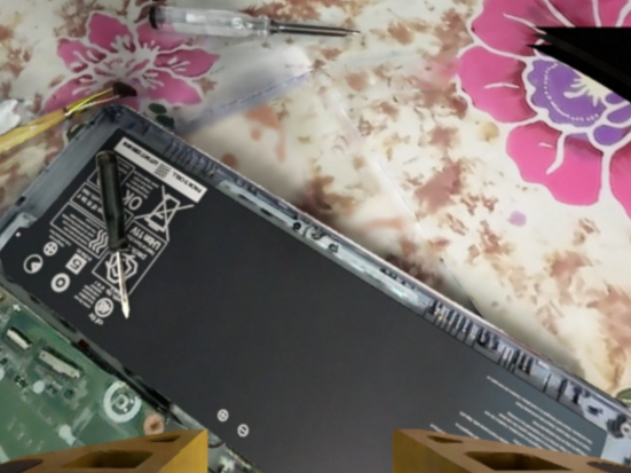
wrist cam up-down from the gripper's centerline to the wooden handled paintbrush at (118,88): 13 centimetres up
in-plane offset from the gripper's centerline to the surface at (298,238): 1 centimetre right, 4 centimetres up
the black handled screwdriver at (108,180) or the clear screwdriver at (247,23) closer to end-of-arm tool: the black handled screwdriver
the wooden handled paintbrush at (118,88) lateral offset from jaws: 10 centimetres left
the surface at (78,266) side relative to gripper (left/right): left
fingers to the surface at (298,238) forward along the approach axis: 9 centimetres
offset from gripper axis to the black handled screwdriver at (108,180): 8 centimetres left, then 7 centimetres up
